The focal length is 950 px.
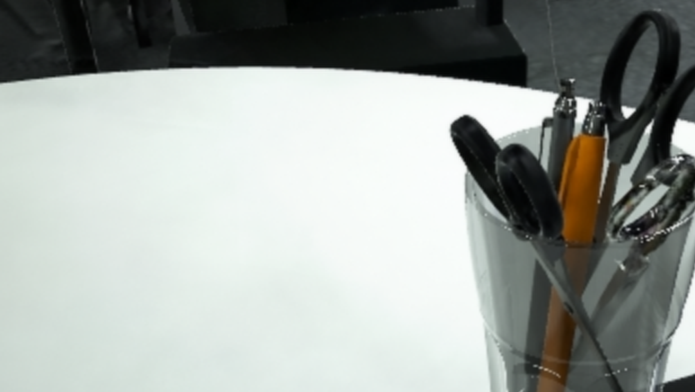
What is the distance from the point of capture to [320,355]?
422mm

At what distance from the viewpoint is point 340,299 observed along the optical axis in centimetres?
45.3

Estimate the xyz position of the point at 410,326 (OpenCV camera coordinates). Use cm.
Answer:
(2.9, 6.0, 43.2)

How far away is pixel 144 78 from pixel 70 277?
0.747ft

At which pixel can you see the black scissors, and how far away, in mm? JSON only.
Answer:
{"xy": [622, 133], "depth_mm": 314}

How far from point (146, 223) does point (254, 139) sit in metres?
0.10

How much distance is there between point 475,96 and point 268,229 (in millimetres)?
185

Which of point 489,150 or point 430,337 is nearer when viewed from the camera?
point 489,150

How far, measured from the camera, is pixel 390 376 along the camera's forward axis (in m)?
0.41

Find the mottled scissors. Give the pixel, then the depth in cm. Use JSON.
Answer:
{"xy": [690, 193], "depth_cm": 27.3}

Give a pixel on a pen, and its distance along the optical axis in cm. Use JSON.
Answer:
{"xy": [561, 146], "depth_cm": 32.6}

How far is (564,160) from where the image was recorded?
0.33 metres

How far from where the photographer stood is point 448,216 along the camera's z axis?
0.50m

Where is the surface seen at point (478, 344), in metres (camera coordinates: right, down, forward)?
(0.058, 0.066, 0.417)

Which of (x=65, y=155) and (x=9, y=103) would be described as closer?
(x=65, y=155)

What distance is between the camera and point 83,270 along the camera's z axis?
492 millimetres

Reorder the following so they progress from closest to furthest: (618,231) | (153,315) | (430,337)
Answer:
(618,231)
(430,337)
(153,315)

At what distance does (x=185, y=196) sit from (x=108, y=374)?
0.464ft

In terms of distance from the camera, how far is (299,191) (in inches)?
21.13

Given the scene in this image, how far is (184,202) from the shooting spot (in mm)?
538
